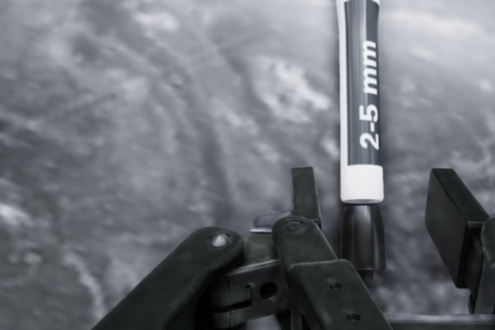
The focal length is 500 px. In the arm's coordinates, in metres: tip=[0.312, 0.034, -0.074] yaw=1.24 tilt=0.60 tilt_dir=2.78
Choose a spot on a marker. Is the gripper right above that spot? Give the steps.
Marker: pixel (357, 67)
Where the gripper would land: (365, 193)
Offset right in the picture ≈ -0.001 m
Offset up in the picture ≈ 0.046 m
Picture right, in the arm's axes = (cos(yaw), sin(yaw)) = (cos(1.24), sin(1.24)) = (0.325, 0.946)
Picture up, in the arm's axes = (-sin(yaw), cos(yaw)) = (-0.946, 0.325)
Move = offset right × picture right + offset up × picture up = -0.001 × (0.325, 0.946) + 0.046 × (-0.946, 0.325) = (-0.044, 0.014) m
Goal = tip + move = (0.312, 0.034) + (-0.044, 0.014) = (0.268, 0.048) m
Distance to move = √((-0.044)² + 0.014²) = 0.046 m
Lined up (within 0.02 m)? 0.046 ≥ 0.02, so no
